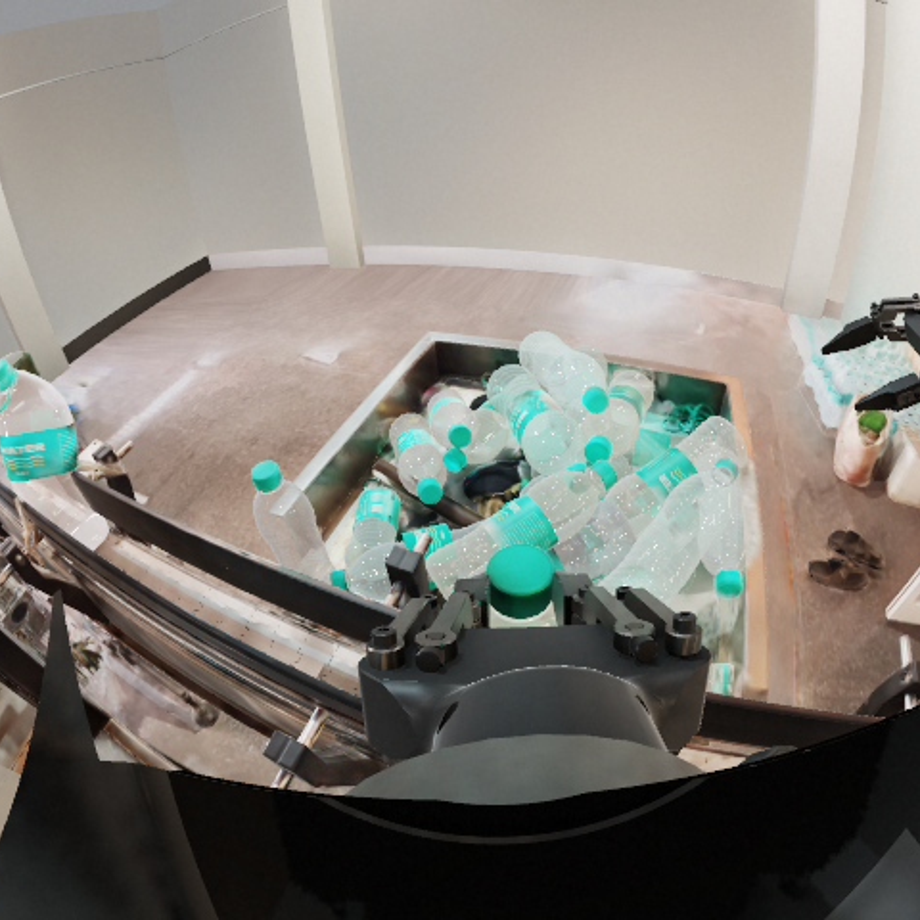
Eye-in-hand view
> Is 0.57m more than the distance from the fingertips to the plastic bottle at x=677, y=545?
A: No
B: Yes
B
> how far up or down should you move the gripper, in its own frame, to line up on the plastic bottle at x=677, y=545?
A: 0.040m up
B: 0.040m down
B
